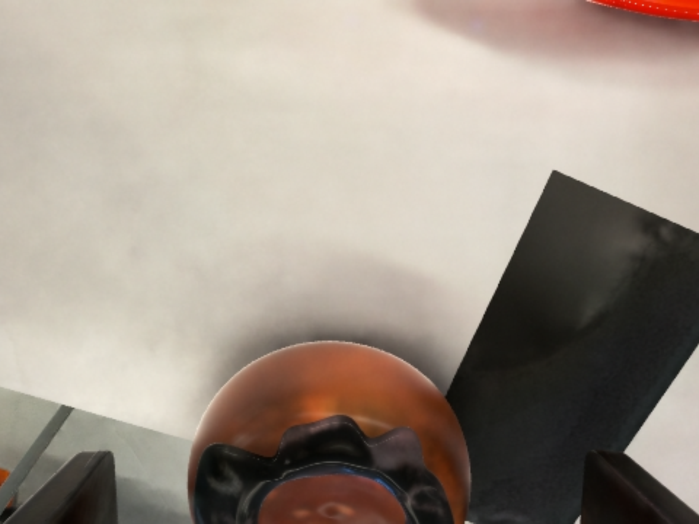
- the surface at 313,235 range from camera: 10.6 cm
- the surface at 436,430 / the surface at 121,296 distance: 7.2 cm
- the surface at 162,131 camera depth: 9.7 cm
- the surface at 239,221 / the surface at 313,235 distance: 1.6 cm
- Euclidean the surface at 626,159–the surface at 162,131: 9.3 cm
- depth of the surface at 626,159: 10.4 cm
